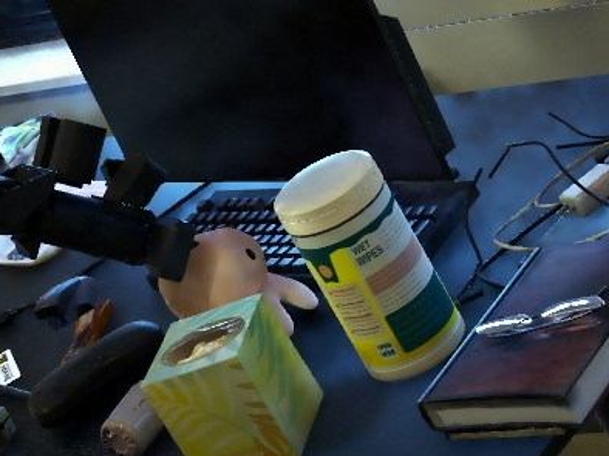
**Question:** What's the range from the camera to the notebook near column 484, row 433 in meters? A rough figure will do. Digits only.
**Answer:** 2.4

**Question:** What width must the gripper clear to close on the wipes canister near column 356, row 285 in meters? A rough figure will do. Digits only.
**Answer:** 0.1

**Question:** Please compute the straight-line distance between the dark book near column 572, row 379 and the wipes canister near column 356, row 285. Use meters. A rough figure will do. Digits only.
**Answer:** 0.3

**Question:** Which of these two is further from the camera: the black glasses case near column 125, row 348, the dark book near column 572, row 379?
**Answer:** black glasses case

